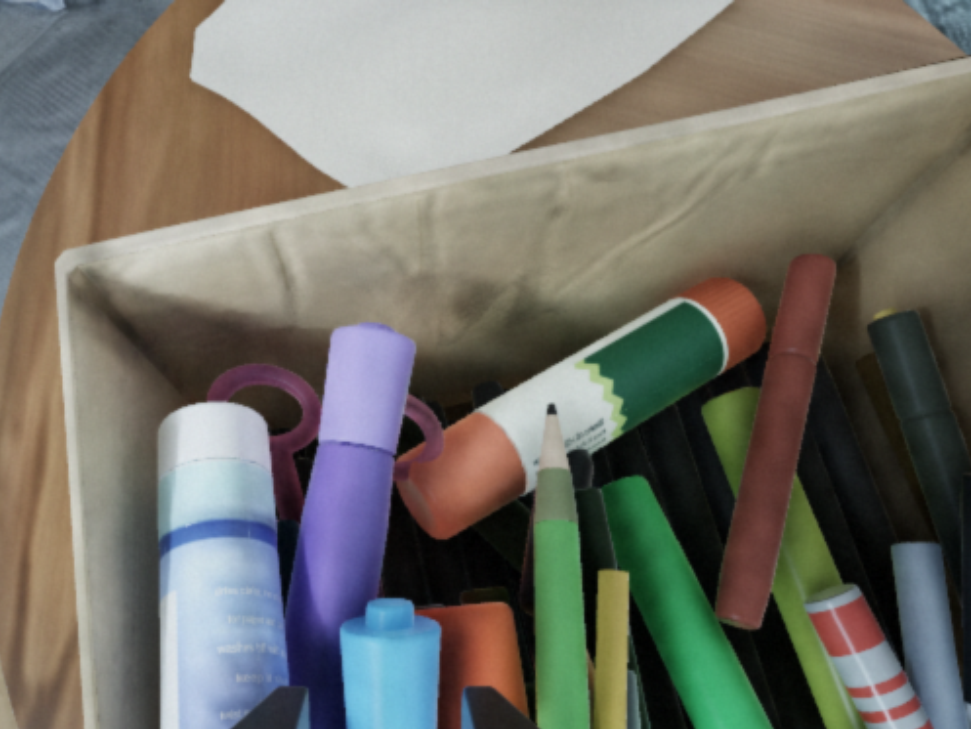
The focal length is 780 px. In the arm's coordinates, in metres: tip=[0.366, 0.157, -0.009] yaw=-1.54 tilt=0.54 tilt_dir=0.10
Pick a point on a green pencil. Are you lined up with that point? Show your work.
Green pencil: at (557, 708)
Where the gripper would land: (392, 713)
Error right in the picture ≈ 0.030 m
Error up in the picture ≈ 0.000 m
Picture right, in the arm's axes = (cos(yaw), sin(yaw)) = (cos(-1.54), sin(-1.54)) = (0.031, -1.000)
Picture up, in the arm's axes = (-sin(yaw), cos(yaw)) = (1.000, 0.031)
Move = error right × picture right + error up × picture up = 0.030 × (0.031, -1.000) + 0.000 × (1.000, 0.031) = (0.001, -0.030) m
Goal = tip + move = (0.366, 0.157) + (0.001, -0.030) = (0.367, 0.127) m
Distance to move = √(0.001² + (-0.030)²) = 0.030 m
Lined up (within 0.02 m)? 0.030 ≥ 0.02, so no
